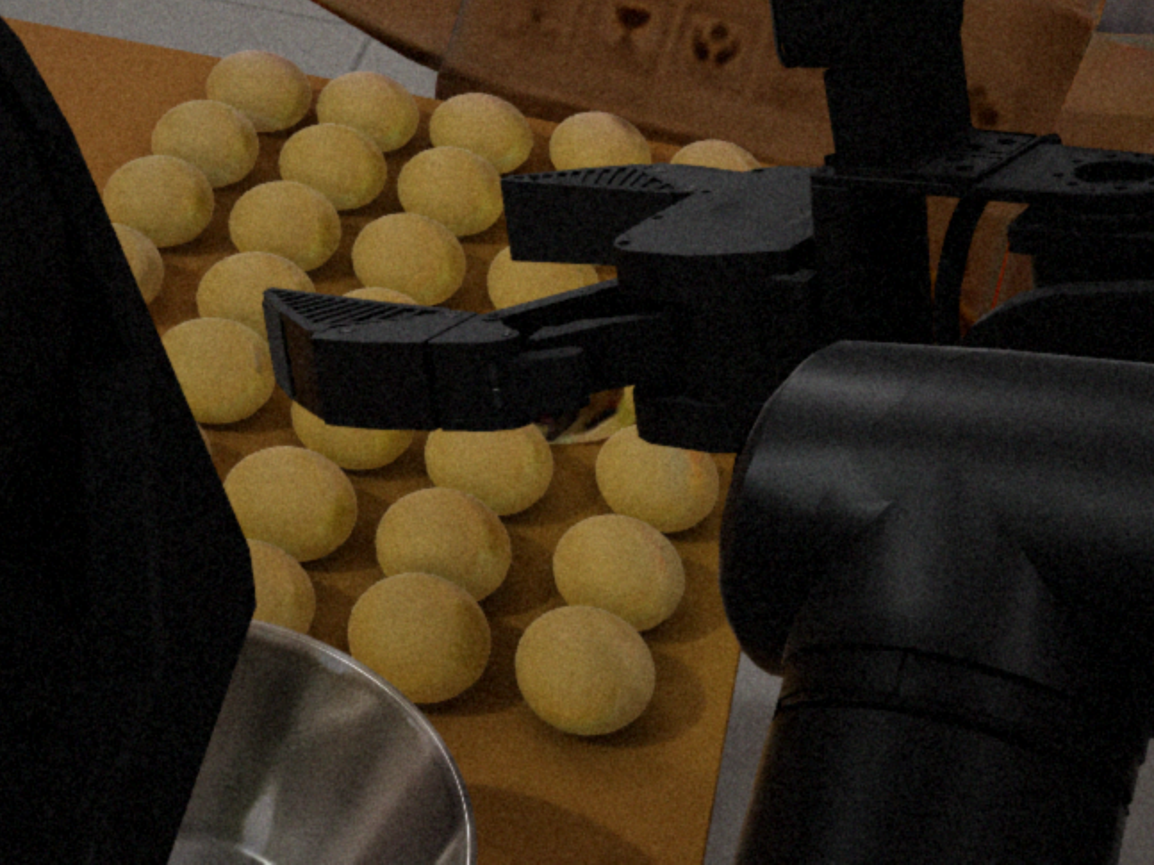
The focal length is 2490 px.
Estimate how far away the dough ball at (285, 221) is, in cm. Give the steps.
Real span: about 4.8 cm
Edge pixels: (233, 207), (340, 237)
Span in the image = sqrt((340 - 233)^2 + (237 - 207)^2) = 111 px
Depth = focal length * real span / span in the image = 2490 * 4.8 / 111 = 107.7 cm
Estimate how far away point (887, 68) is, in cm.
59.8
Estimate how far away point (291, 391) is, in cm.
68.1
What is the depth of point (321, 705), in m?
0.776
